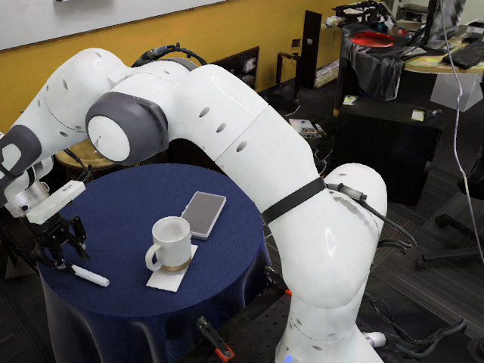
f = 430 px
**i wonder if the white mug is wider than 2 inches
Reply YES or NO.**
YES

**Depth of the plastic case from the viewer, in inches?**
About 47.0 inches

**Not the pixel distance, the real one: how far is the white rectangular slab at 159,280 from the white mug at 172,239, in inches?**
About 4.2 inches

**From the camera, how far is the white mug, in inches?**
About 42.2 inches

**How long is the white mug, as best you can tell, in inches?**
About 5.1 inches

